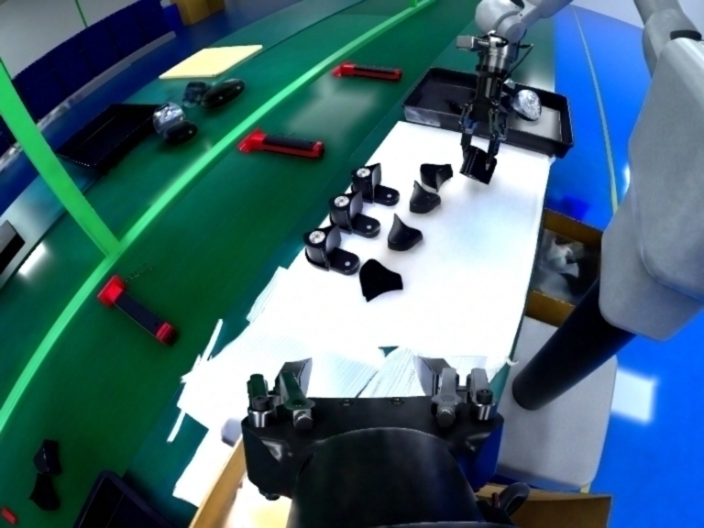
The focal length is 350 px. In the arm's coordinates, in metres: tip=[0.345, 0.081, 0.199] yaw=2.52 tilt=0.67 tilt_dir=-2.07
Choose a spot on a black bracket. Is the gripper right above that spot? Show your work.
Black bracket: pixel (327, 250)
Where the gripper would land: (377, 430)
Error right in the image: about -0.066 m
Error up in the image: about 0.288 m
Image right, in the arm's axes = (cos(yaw), sin(yaw)) = (cos(2.52), sin(2.52)) = (-0.813, 0.582)
Image up, in the arm's axes = (-sin(yaw), cos(yaw)) = (-0.582, -0.813)
Move = error right * image right + error up * image up = -0.066 * (-0.813, 0.582) + 0.288 * (-0.582, -0.813) = (-0.114, -0.273) m
New position = tip + move = (0.345, 0.081) + (-0.114, -0.273) = (0.231, -0.192) m
Distance to move = sqrt((-0.114)^2 + (-0.273)^2) = 0.296 m
Lined up (within 0.02 m)? 0.296 >= 0.02, so no
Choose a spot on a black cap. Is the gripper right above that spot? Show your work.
Black cap: pixel (383, 279)
Where the gripper would land: (377, 430)
Error right in the image: about 0.023 m
Error up in the image: about 0.231 m
Image right, in the arm's axes = (cos(yaw), sin(yaw)) = (cos(2.52), sin(2.52)) = (-0.813, 0.582)
Image up, in the arm's axes = (-sin(yaw), cos(yaw)) = (-0.582, -0.813)
Move = error right * image right + error up * image up = 0.023 * (-0.813, 0.582) + 0.231 * (-0.582, -0.813) = (-0.153, -0.174) m
New position = tip + move = (0.345, 0.081) + (-0.153, -0.174) = (0.192, -0.093) m
Distance to move = sqrt((-0.153)^2 + (-0.174)^2) = 0.232 m
Lined up (within 0.02 m)? 0.232 >= 0.02, so no
